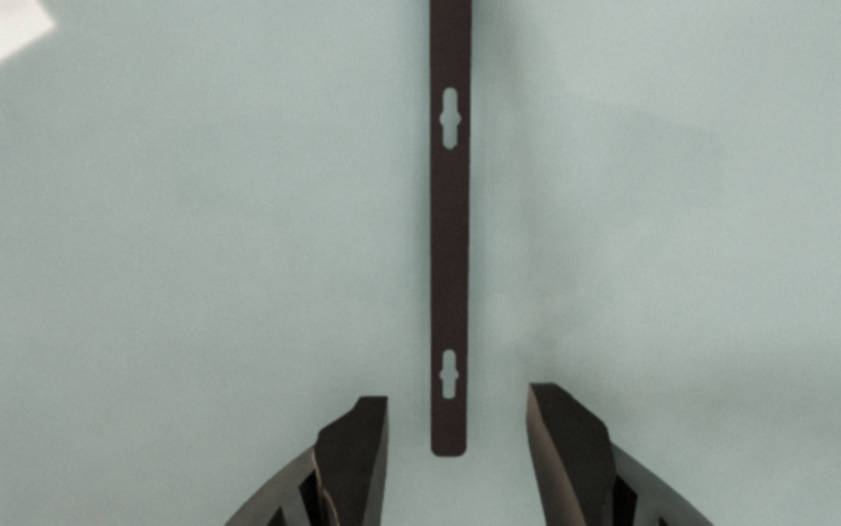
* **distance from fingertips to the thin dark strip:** 21 mm
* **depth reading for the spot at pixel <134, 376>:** 159 mm
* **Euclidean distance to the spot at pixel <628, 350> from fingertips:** 35 mm
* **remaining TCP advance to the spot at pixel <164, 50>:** 28 mm
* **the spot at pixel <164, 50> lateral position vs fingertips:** left: 41 mm
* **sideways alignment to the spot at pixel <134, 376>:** left: 52 mm
